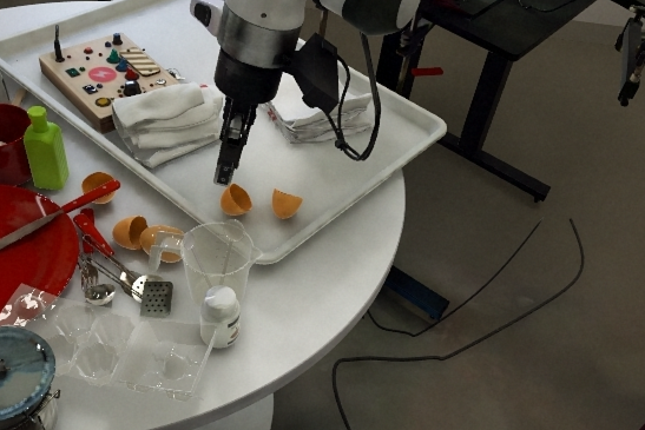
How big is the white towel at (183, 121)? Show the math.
Real span ≈ 15.0 cm
Edge pixels: (120, 137), (220, 112)
Span in pixels = √((220 - 120)² + (137 - 112)²) = 103 px
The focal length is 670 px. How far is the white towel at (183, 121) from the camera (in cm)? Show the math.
Depth = focal length · real span / span in pixels = 670 · 15.0 / 103 = 97.6 cm
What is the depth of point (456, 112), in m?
2.494
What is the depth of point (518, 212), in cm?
214.4
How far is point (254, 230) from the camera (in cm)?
91.7
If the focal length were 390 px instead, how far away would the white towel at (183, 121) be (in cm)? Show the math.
Depth = focal length · real span / span in pixels = 390 · 15.0 / 103 = 56.8 cm
